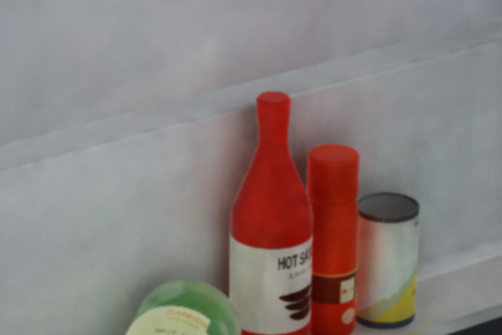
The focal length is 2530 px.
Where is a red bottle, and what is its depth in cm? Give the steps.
Pixel: (285, 288)
Opposite edges: (230, 224), (312, 226)
Size in pixels = √((312 − 230)² + (226 − 224)²) = 82 px
Real size ≈ 3.2 cm
Depth = focal length × real size ÷ size in pixels = 2530 × 3.2 ÷ 82 = 98.7 cm
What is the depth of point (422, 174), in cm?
107.2
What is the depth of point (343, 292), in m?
1.026
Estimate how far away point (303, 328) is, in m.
1.019
